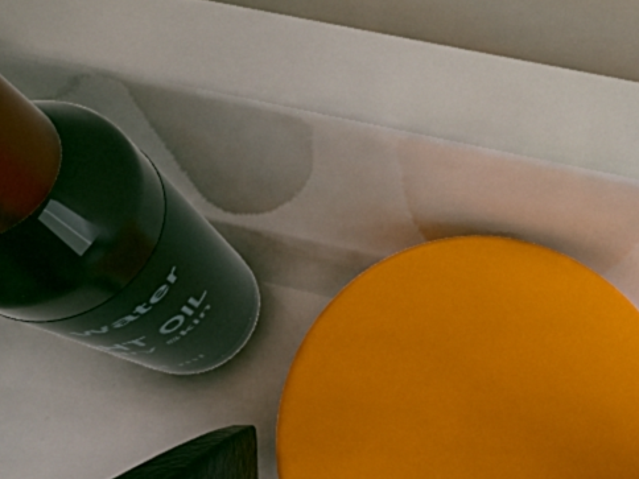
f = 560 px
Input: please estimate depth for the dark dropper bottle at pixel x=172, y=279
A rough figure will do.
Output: The dark dropper bottle at pixel x=172, y=279 is at a depth of 11 centimeters.
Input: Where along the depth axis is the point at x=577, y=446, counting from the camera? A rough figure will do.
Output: The point at x=577, y=446 lies at roughly 9 centimeters from the camera.
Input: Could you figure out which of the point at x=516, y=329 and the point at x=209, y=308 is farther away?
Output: Of the point at x=516, y=329 and the point at x=209, y=308, the more distant from the viewpoint is the point at x=209, y=308.
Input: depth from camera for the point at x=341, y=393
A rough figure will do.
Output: Measured from the camera, the point at x=341, y=393 is 10 centimeters away.
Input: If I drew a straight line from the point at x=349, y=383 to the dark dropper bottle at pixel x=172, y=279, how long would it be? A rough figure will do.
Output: distance from the point at x=349, y=383 to the dark dropper bottle at pixel x=172, y=279 is roughly 4 centimeters
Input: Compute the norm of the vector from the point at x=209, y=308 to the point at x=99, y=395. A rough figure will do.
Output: Going straight from the point at x=209, y=308 to the point at x=99, y=395 covers 5 centimeters.
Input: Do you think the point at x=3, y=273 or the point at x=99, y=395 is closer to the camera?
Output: When the point at x=3, y=273 and the point at x=99, y=395 are compared by distance to the camera, the closer is the point at x=3, y=273.
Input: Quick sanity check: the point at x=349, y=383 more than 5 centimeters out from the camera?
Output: Yes.
